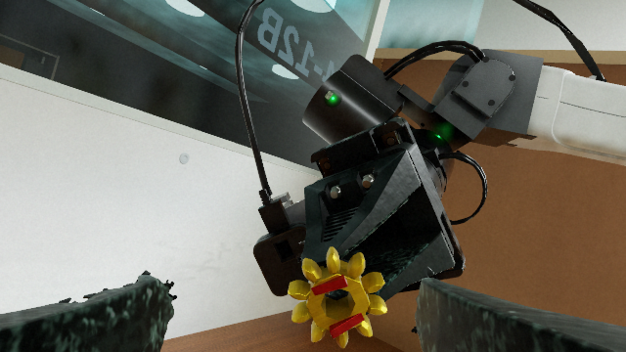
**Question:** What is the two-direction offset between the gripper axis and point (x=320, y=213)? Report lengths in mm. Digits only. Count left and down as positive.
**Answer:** [-8, 17]

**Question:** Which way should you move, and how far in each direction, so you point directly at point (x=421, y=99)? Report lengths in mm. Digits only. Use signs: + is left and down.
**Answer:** [-88, -36]

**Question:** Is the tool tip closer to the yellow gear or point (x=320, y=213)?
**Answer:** yellow gear

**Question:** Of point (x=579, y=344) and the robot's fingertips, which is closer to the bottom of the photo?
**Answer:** point (x=579, y=344)

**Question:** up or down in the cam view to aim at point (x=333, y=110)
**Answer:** up

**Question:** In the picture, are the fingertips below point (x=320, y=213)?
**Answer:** yes

